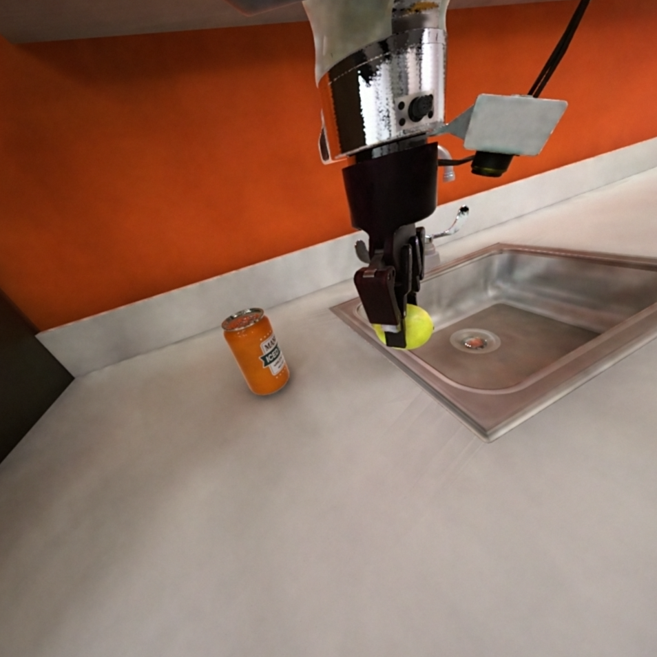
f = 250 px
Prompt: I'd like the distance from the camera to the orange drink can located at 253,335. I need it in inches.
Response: ~11.2 inches

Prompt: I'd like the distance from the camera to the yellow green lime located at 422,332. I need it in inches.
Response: ~10.2 inches

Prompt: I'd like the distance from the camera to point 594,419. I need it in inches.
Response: ~8.4 inches

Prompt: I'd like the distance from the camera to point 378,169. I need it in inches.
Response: ~7.0 inches

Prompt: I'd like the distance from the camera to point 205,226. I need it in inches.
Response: ~19.8 inches

